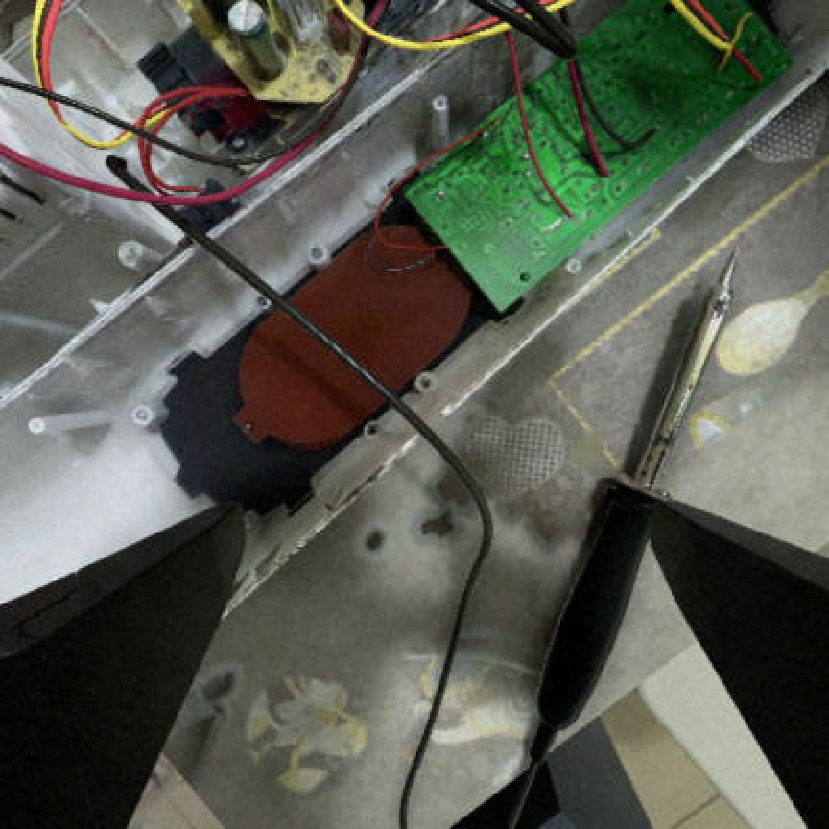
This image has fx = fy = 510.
Give the along-axis distance from the fingertip plane to the soldering iron at pixel column 592, row 634. Roughly is fine. Reply in plain English.
Moving straight along its axis, the tool tip reaches the level of the soldering iron at pixel column 592, row 634 after 3 inches.
If I wanted my jaws lined up with point column 716, row 54, how far would I slide sideways? Roughly is fine. Reply in plain English.
The sideways correction needed to align the end effector with point column 716, row 54 is 4 inches right.
Give the two-axis move, ignoring depth, that centers the gripper on the soldering iron at pixel column 592, row 634. Roughly is fine. Reply in plain English.
To line the gripper up with the soldering iron at pixel column 592, row 634, it should move 3 inches right and 4 inches down.
For the fingertips to meet point column 607, row 93, what sideways, vertical and forward/back shift is required? Roughly is fine. Reply in plain English.
To bring the fingertips to point column 607, row 93, the gripper must move 3 inches right, 4 inches up and 5 inches forward.
How far is point column 716, row 54 beyond where the jaws currently end, along the gripper axis? Roughly is fine. Reply in plain English.
Ignoring sideways offset, point column 716, row 54 is ahead of the fingertips along the approach axis by 5 inches.
Figure out the distance from the fingertips to point column 772, row 60. Roughly is fine. Reply in plain English.
Distance from the claw tips to point column 772, row 60 is estimated at 9 inches.
Where does point column 716, row 54 lie vertically with respect to the gripper's line of approach, according to the wrist camera? Roughly is fine. Reply in plain English.
Seen from the wrist camera, point column 716, row 54 sits off the gripper axis vertically, at 5 inches up.
